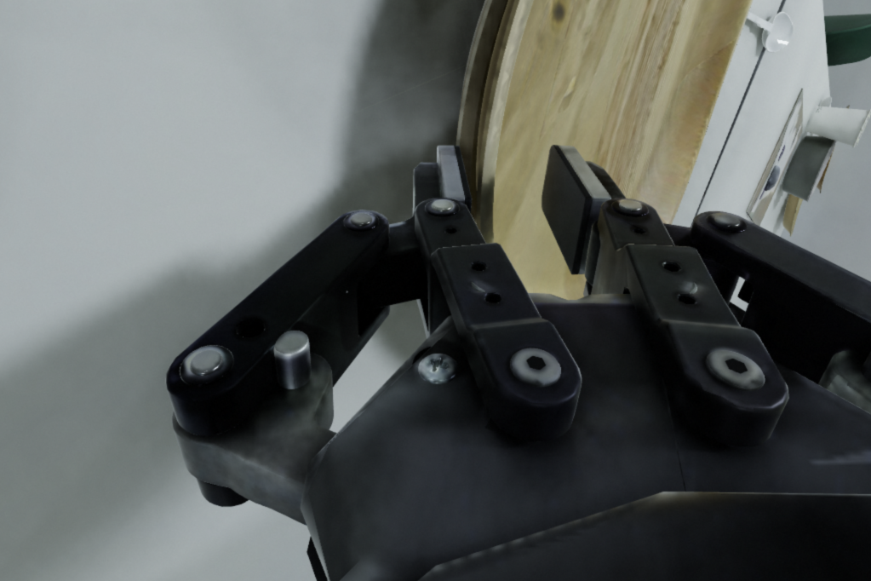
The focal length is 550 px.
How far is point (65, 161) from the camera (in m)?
0.11
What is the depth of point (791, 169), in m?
1.15
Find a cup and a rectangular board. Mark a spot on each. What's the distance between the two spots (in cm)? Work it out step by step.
Cup: pixel (835, 118), depth ≈ 109.5 cm
Rectangular board: pixel (785, 142), depth ≈ 94.7 cm
Gap in the image plane ≈ 21.6 cm
Depth gap = 109.5 - 94.7 = 14.8 cm
Straight-line distance = sqrt(gap in the image plane^2 + depth gap^2) = sqrt(21.6^2 + 14.8^2) = 26.2 cm
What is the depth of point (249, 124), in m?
0.14
